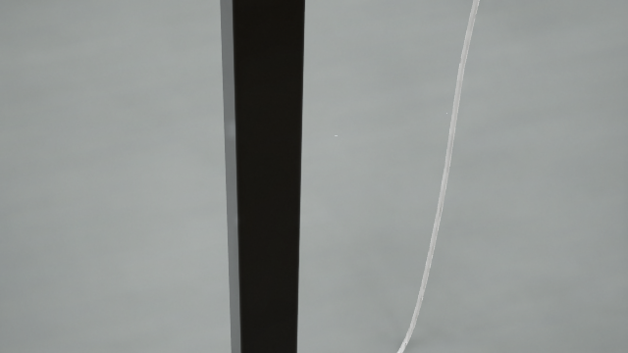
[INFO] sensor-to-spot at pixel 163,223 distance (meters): 1.38
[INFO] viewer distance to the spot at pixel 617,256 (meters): 1.37
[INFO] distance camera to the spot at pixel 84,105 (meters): 1.44
